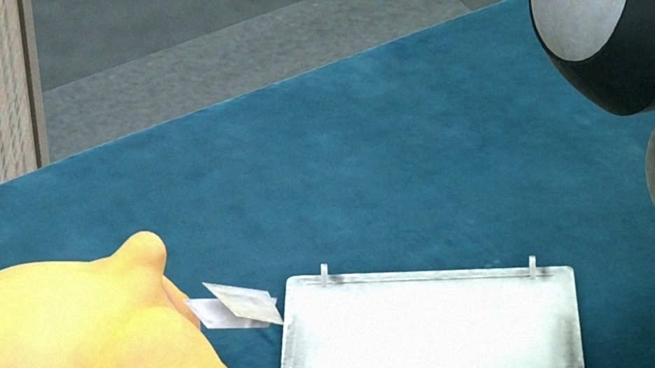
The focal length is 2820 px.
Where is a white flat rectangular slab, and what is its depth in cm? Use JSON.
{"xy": [478, 344], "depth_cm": 135.0}
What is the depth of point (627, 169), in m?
1.46
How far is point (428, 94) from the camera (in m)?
1.53
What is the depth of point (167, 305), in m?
1.27
